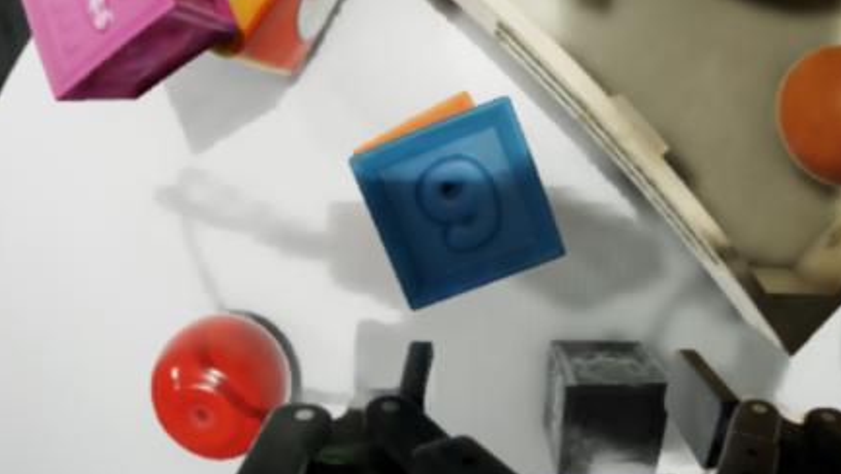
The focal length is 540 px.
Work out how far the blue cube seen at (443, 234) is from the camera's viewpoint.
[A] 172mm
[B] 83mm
[A]
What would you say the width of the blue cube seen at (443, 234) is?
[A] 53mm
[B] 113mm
[A]
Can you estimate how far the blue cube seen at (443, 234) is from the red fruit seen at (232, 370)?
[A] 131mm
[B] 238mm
[A]
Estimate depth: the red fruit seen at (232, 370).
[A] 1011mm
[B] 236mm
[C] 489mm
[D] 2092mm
[B]
